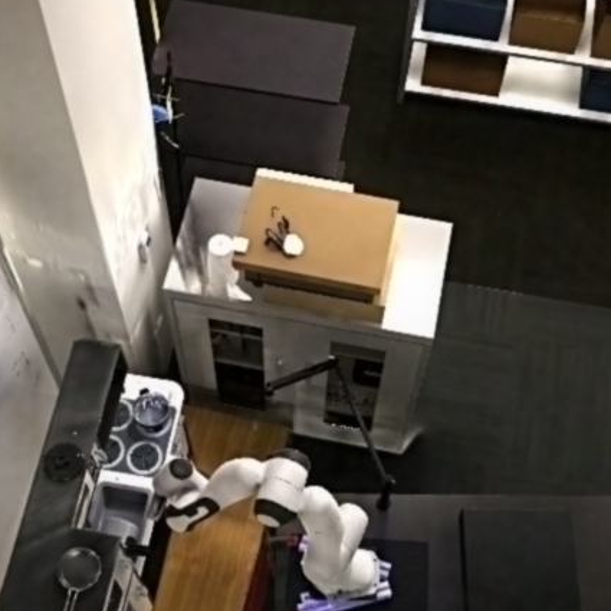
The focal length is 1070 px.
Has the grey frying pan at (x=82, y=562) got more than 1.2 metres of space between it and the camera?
Yes
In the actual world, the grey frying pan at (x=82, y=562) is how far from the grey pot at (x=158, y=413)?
0.72 metres
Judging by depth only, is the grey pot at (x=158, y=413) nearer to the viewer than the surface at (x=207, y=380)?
Yes
